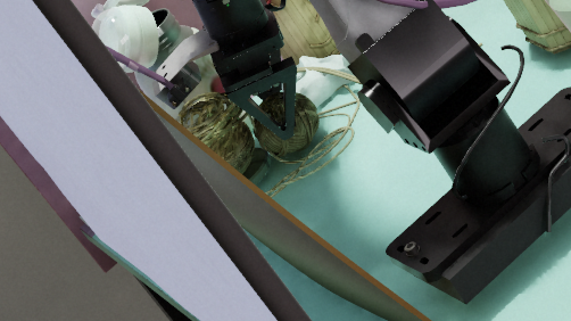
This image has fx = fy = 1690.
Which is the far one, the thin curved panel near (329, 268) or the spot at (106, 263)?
the spot at (106, 263)
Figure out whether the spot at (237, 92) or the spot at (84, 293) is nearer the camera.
the spot at (237, 92)
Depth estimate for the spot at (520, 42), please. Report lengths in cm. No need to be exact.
~153 centimeters
